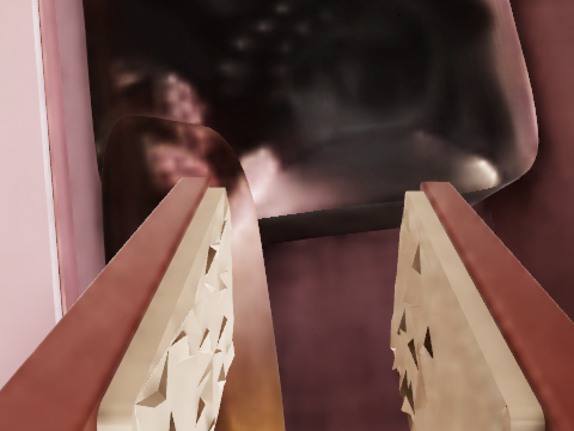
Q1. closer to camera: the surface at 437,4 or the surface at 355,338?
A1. The surface at 437,4.

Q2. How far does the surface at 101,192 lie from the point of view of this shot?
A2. 4.2 inches.

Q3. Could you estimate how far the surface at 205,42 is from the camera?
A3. 4.3 inches.

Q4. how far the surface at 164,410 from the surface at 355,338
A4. 4.1 inches.

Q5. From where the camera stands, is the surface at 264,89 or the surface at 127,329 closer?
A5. The surface at 127,329.

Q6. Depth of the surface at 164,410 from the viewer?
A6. 1.5 inches.

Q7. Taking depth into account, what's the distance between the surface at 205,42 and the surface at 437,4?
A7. 1.9 inches.

